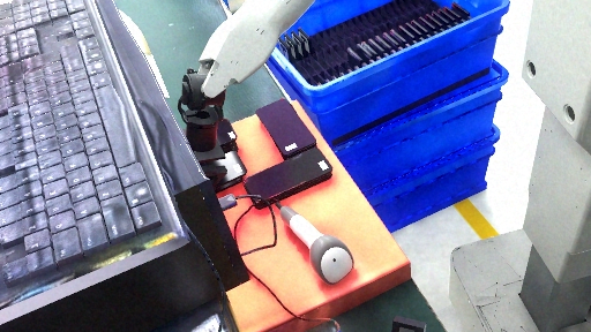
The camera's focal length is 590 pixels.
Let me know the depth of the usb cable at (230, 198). From where the picture was taken, the usb cable at (230, 198) is about 25.4 inches away.
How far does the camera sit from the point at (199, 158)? The point at (199, 158) has a depth from the camera of 42.8 inches.
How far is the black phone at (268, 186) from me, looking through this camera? The camera sees the black phone at (268, 186) at a depth of 45.1 inches.
